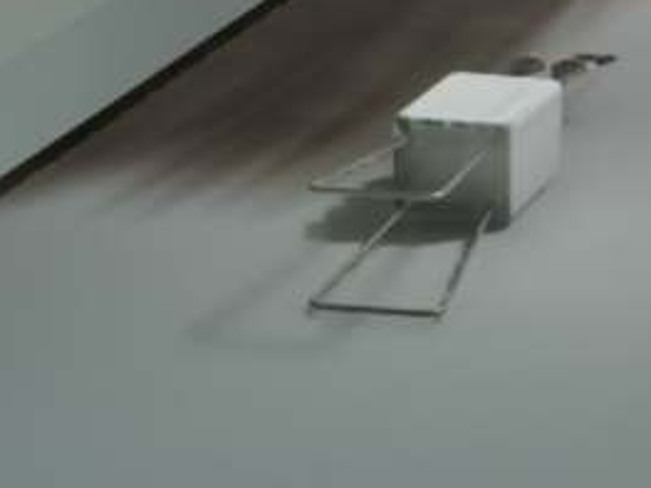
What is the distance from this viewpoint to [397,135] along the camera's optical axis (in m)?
0.694

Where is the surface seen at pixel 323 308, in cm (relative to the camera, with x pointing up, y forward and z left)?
(-0.9, 64.7, 0.0)

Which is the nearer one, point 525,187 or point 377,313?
point 377,313

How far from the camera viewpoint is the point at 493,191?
692 millimetres

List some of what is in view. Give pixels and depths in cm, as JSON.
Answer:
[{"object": "white block", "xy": [518, 139], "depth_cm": 69.4}]

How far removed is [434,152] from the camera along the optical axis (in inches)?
27.28

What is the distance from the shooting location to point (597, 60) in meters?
0.759

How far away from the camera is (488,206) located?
0.691m

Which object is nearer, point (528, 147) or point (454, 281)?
point (454, 281)

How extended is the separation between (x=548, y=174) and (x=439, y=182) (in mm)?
28

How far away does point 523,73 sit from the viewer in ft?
2.446

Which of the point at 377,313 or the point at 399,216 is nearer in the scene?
the point at 377,313

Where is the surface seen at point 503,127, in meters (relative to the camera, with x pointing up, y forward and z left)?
(0.018, 0.690, -0.027)

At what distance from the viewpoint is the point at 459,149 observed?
0.692 meters

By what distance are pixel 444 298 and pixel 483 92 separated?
2.74 inches

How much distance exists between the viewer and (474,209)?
69.4 centimetres

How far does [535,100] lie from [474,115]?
15 millimetres

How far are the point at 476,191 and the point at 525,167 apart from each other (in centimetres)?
1.1
